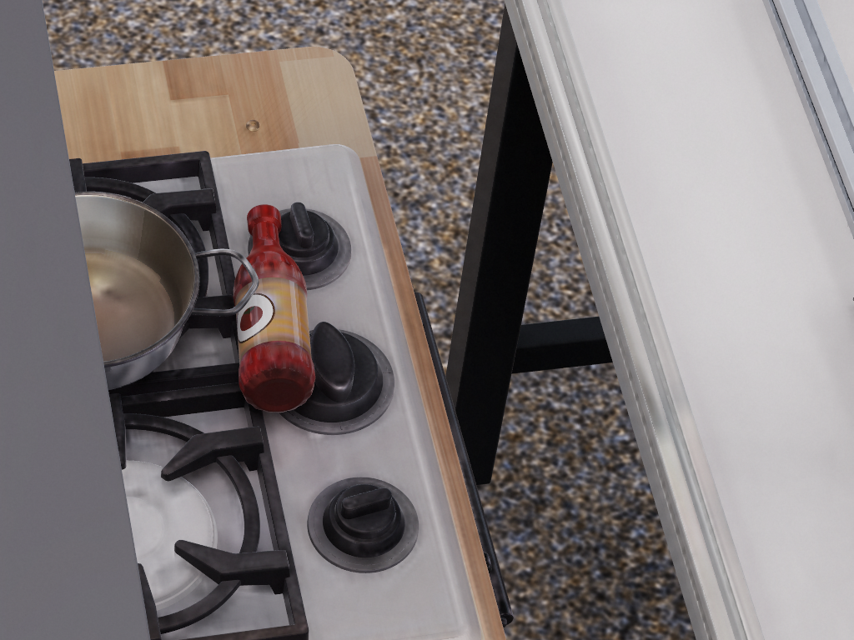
Question: The stove knob at (359,516) — how wide is it in reality (mm)?
Answer: 35

